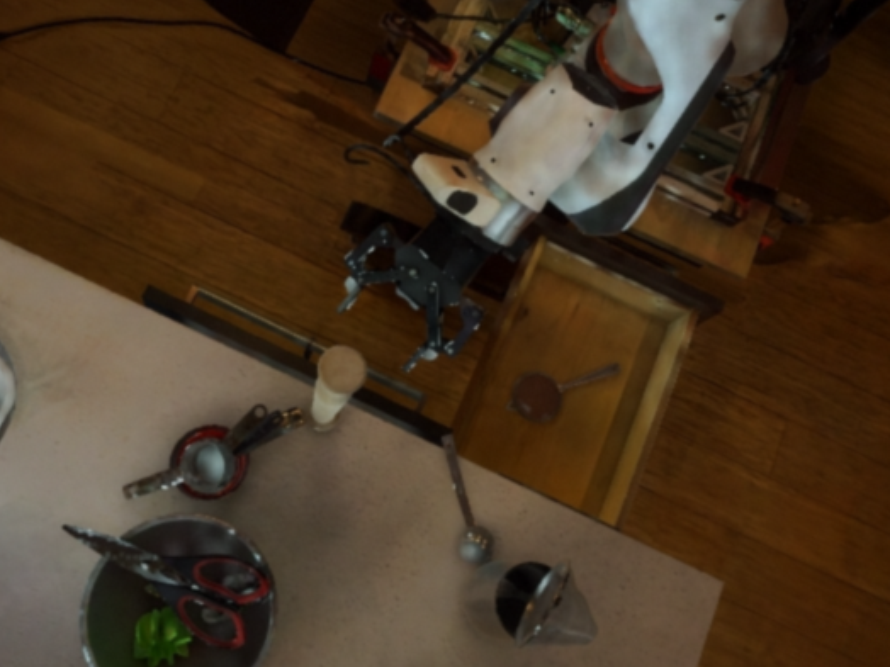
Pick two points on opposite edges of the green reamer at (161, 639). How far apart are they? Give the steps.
Actual size ≈ 5.1 cm
Endpoints: (156, 609), (165, 658)
Size in pixels = √((165 − 156)² + (658 − 609)²) = 50 px
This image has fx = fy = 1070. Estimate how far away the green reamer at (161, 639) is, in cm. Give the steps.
Depth = focal length × actual size ÷ size in pixels = 1070 × 5.1 ÷ 50 = 109.1 cm
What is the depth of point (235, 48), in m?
2.363
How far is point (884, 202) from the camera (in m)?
2.500
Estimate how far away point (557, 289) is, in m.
1.669
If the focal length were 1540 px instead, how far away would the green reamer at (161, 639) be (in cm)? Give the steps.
Depth = focal length × actual size ÷ size in pixels = 1540 × 5.1 ÷ 50 = 157.1 cm
